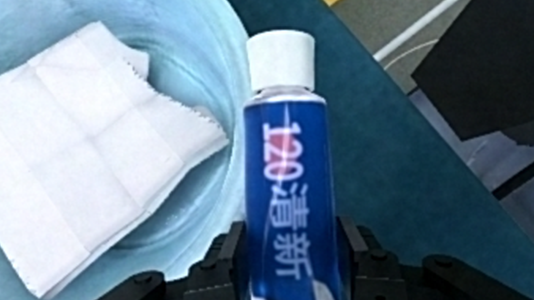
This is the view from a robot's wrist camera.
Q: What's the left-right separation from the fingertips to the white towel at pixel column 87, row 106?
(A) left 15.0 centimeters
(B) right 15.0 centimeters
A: (A)
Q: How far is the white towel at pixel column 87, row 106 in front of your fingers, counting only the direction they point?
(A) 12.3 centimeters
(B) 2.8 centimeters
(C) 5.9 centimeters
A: (A)
